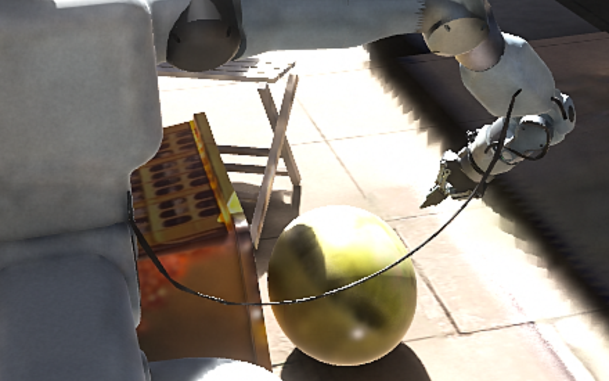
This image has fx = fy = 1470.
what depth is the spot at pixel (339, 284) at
approx. 7.7 ft
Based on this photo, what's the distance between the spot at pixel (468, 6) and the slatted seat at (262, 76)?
approx. 3.6 ft
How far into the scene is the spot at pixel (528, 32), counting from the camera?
approx. 13.8 ft
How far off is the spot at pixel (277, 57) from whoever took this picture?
approx. 13.5 ft
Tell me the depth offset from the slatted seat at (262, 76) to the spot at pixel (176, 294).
approx. -2.8 ft
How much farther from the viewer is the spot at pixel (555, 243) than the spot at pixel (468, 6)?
approx. 3.1 ft
